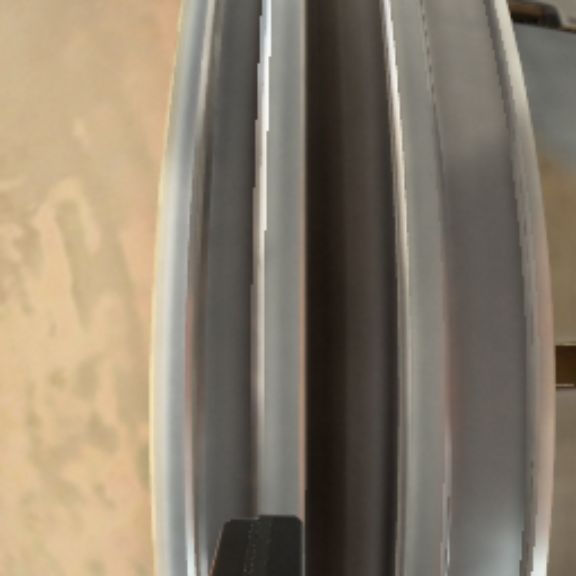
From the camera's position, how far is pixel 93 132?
0.468 ft

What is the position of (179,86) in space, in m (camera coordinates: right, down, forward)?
(-0.023, -0.042, 0.102)

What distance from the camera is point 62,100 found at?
145 millimetres

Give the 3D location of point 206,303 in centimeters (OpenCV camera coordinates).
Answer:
(-1.6, 0.3, 10.0)

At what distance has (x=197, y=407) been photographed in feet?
0.313

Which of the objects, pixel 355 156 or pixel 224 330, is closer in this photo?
pixel 224 330

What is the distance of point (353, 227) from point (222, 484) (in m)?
0.063

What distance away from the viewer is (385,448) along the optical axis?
11.0 cm

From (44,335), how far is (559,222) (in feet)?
0.571

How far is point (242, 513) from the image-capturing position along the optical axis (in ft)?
0.305

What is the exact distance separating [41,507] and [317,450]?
81 mm

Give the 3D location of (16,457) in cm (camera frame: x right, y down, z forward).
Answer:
(-7.7, 4.8, 12.8)

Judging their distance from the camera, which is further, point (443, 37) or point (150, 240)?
point (150, 240)

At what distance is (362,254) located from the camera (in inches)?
4.61

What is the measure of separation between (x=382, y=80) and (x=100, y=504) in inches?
5.28

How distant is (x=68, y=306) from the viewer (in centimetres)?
13.5

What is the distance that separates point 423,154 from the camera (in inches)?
4.01

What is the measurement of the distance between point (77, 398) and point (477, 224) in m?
0.109

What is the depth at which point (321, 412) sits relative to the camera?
11.2 centimetres

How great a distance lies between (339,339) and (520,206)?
0.166 ft
